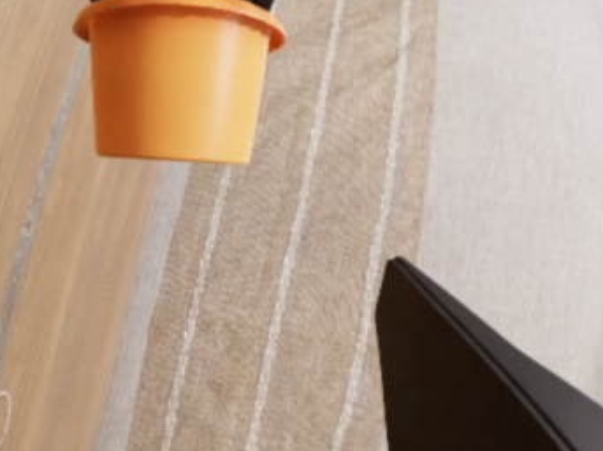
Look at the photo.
- Which one is farther, camera-wise: the orange stacking cup at (204, 60) or point (470, 121)?
- point (470, 121)
- Depth reading at point (134, 130)? Roughly is fine.
- 11 cm
- Let me check the distance from point (596, 32) to point (470, 121). Roughly is fine.
- 36 cm
